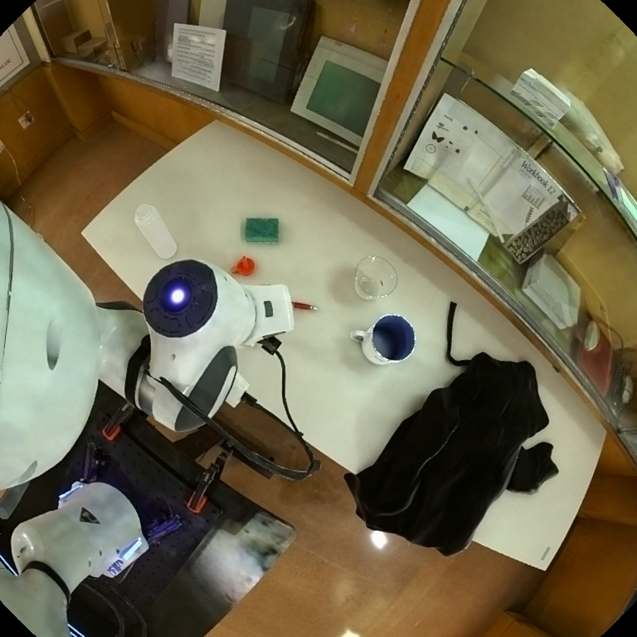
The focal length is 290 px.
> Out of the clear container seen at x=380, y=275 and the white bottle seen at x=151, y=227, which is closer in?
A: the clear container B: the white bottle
B
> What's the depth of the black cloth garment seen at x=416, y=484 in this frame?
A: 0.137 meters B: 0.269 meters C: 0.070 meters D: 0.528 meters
D
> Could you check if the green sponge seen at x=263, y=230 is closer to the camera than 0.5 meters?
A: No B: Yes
A
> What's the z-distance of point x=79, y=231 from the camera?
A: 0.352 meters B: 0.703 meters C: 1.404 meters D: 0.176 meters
C
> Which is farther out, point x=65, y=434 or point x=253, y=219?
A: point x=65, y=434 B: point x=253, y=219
B
